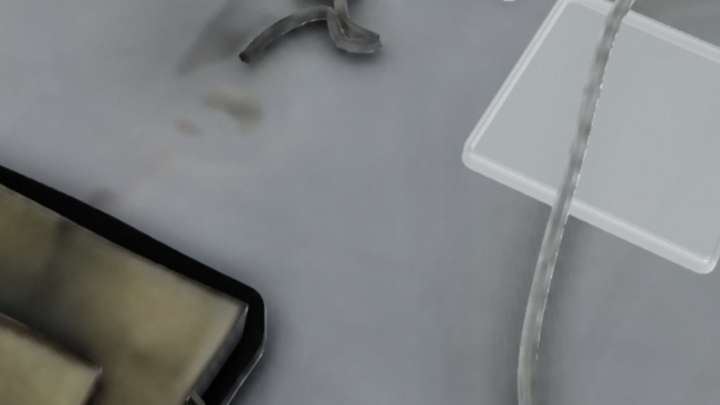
Pixel (207, 20) appears at a camera distance of 42 cm.
The segment joining pixel (580, 242) and pixel (19, 197) has a length of 11 cm.
As the crow flies, pixel (207, 20) to pixel (320, 387) is 9 cm.
